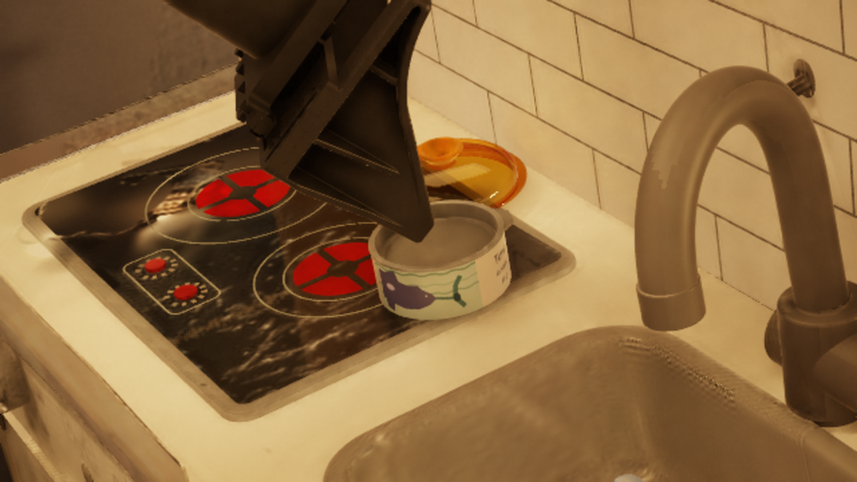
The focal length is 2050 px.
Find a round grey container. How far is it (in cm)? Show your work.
Location: (468, 252)
Opposite edges: (375, 275), (505, 245)
Apparent size = sqrt((505 - 375)**2 + (275 - 245)**2) = 133 px
Actual size ~ 6.4 cm
Distance from the camera = focal length * actual size / apparent size = 2050 * 6.4 / 133 = 98.6 cm
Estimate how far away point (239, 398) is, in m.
0.934
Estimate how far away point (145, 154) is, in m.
1.183
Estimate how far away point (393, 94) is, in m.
0.863
